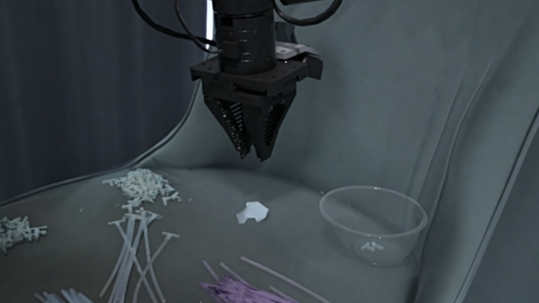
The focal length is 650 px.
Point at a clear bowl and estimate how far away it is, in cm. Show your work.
Pixel: (365, 211)
Opposite edges: (324, 195), (414, 244)
Size in the image = sqrt((414 - 324)^2 + (244 - 195)^2) = 102 px
Real size: about 10.5 cm
Distance from the camera = focal length * real size / size in the image = 650 * 10.5 / 102 = 66.9 cm
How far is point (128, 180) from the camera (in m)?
0.750
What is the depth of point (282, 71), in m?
0.617
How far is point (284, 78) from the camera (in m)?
0.605
